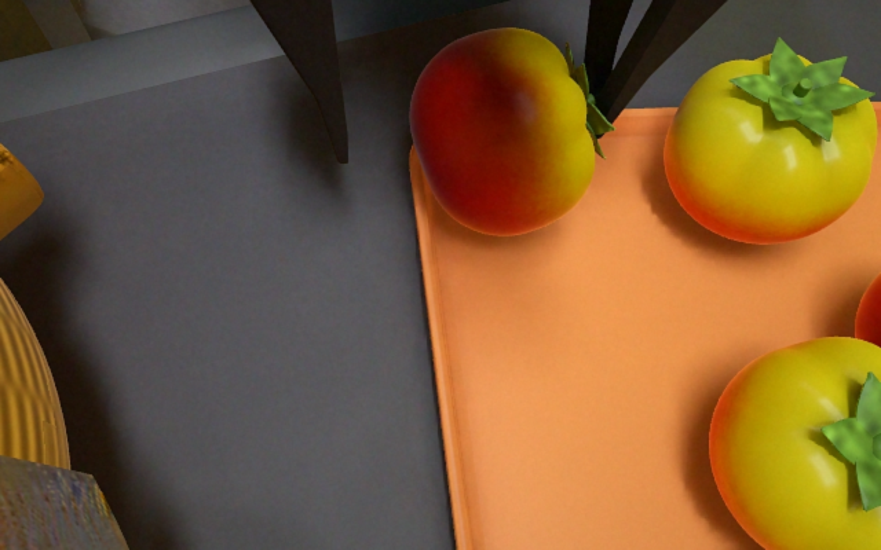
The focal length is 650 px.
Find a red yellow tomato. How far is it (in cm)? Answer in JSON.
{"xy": [526, 147], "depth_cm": 19.9}
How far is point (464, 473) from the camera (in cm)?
21.7
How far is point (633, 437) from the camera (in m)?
0.229
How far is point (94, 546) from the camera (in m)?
0.134
